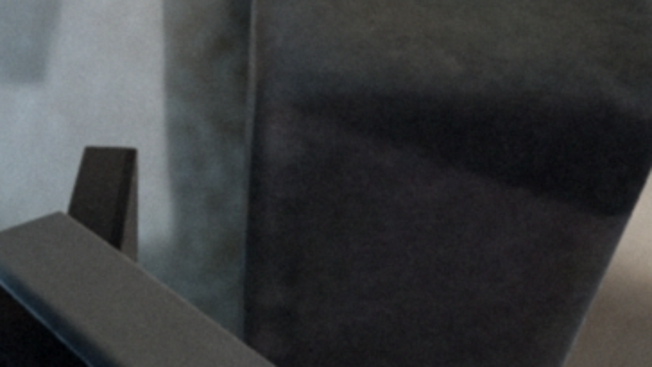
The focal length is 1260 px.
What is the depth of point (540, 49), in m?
0.148
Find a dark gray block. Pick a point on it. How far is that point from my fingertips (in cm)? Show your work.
Where the fingertips would meet: at (428, 197), depth ≈ 17.0 cm
Dark gray block: at (484, 128), depth ≈ 14.7 cm
Forward = object depth − fingertip depth = 14.7 − 17.0 = -2.3 cm
Right of the fingertips ≈ 0.2 cm
Down from the fingertips ≈ -0.8 cm
Total distance = √(forward² + right² + down²) = √((-2.3)² + 0.2² + (-0.8)²) = 2.4 cm
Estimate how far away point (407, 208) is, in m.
0.159
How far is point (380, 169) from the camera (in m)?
0.153
